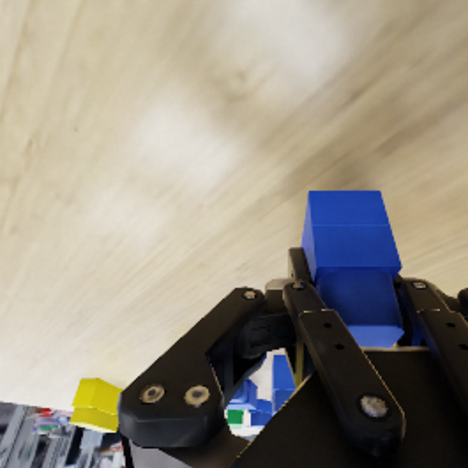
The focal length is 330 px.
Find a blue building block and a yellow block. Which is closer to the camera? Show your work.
Blue building block: pixel (320, 205), depth ≈ 13.8 cm
Yellow block: pixel (96, 410), depth ≈ 49.7 cm
Compare the depths: 13.8 < 49.7
Closer: blue building block
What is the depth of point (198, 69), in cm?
13.4
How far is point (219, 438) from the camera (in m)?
0.07
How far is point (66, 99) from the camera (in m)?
0.15
